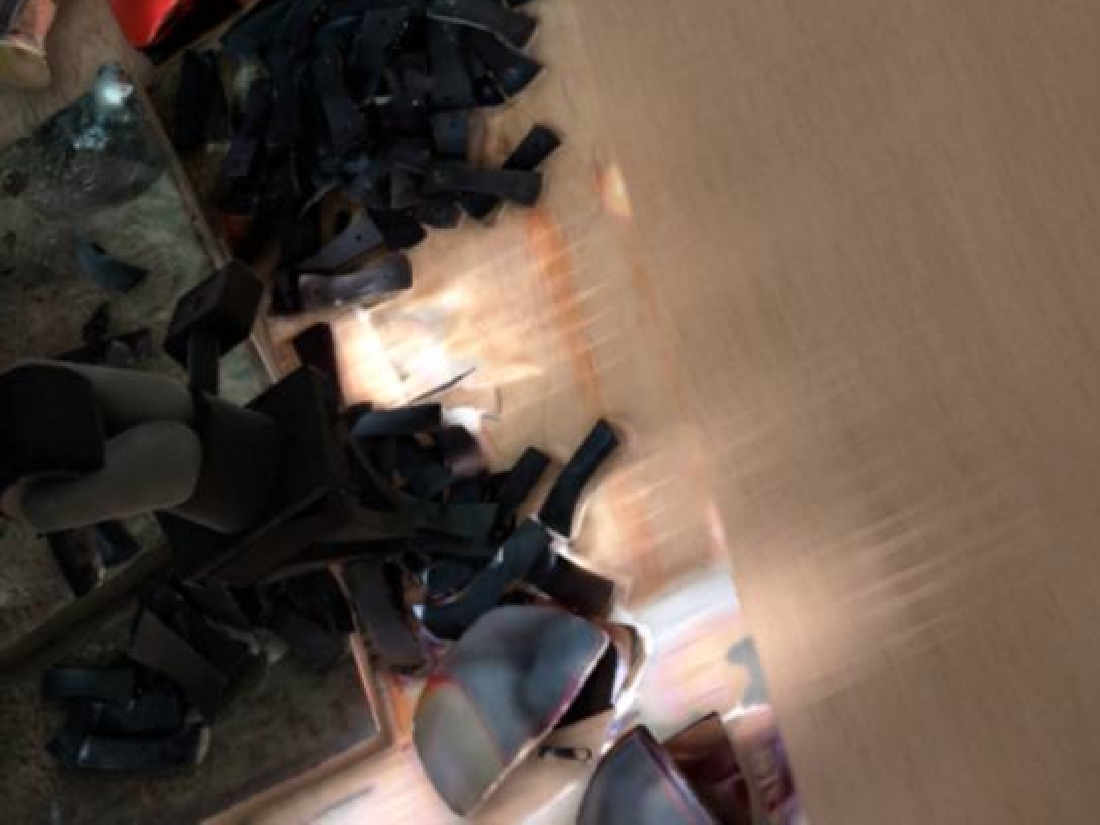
From this vantage point, how far off is the dark strap seen at 279,125 in cm? Round it. Spell it out. -> Two hundred four centimetres.
How long would the grey pouch seen at 499,673 be if I held it up to a ruler in cm? Round it. Spell it out. -> Eleven centimetres.
How long would a straight line from the dark strap seen at 279,125 to the grey pouch seen at 499,673 be in cm? Round it. Spell it out. -> Thirty-four centimetres.
